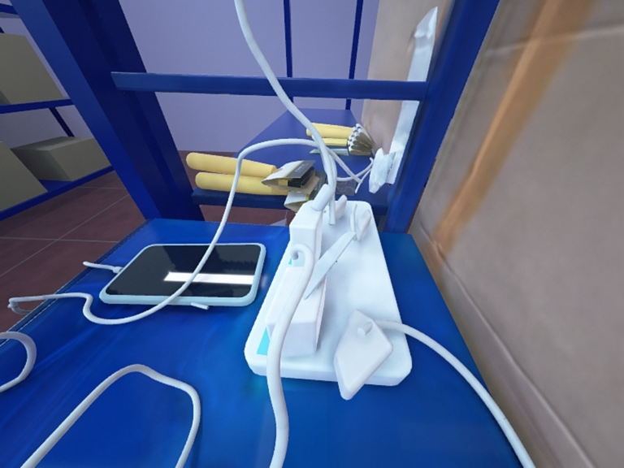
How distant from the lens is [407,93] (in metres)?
0.211

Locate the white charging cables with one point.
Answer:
(275, 372)

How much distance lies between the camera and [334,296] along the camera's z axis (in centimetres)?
17.3

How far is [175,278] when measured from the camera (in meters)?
0.202

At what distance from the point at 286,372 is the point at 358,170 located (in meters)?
0.445

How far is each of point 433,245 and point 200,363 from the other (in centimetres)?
27.1

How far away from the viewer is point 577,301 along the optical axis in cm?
9.7

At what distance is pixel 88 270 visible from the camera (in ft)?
0.725

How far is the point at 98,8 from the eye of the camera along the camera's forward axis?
20.8 centimetres

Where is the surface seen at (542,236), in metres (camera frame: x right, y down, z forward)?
(0.135, 0.002, 0.117)

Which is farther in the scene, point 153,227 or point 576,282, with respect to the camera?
point 153,227

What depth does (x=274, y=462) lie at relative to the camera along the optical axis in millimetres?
62

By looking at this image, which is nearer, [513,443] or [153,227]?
[513,443]

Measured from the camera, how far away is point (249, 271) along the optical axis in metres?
0.211

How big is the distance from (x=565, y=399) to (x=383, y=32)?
3.211 ft

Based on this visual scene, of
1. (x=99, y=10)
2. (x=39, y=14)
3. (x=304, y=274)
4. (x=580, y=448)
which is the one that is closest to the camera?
(x=304, y=274)

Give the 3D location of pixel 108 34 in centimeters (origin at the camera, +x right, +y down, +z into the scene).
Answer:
(-22.5, -22.0, 21.9)

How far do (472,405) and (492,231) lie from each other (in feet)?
0.410
